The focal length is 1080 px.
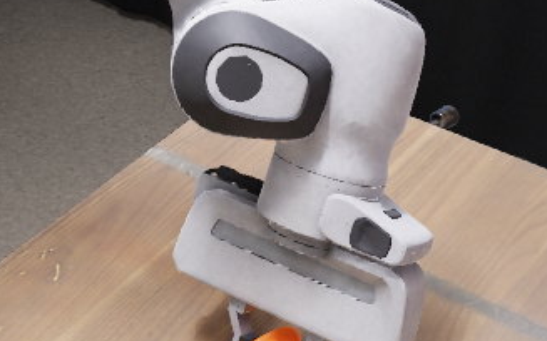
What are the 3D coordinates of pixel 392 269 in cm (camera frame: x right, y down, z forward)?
(8.4, 7.1, 77.0)

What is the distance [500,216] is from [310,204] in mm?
328

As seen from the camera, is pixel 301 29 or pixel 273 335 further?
pixel 273 335

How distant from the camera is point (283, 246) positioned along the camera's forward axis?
32.18 inches

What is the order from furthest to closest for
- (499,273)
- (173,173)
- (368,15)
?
1. (173,173)
2. (499,273)
3. (368,15)

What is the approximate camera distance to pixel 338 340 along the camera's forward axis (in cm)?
79.8

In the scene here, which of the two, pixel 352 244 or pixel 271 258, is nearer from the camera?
pixel 352 244

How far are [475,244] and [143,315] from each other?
1.038 feet

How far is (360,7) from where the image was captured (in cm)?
75.5

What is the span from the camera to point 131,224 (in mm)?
1017

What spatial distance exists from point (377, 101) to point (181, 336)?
28.0 cm

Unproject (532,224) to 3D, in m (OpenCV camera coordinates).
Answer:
(0.246, 0.052, 1.033)

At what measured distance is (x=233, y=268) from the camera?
2.737 ft

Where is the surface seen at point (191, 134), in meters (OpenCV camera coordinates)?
(-0.086, -0.038, 1.136)

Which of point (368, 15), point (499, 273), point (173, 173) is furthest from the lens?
point (173, 173)

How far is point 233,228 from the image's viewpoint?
836mm

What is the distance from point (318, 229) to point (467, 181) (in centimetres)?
34.7

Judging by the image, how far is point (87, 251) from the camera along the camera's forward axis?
986 mm

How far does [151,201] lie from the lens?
1046mm

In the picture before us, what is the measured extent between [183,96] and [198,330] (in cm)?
24.3

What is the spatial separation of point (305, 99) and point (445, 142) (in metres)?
0.419

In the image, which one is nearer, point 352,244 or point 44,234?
point 352,244

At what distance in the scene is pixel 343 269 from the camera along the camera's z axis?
2.600 ft
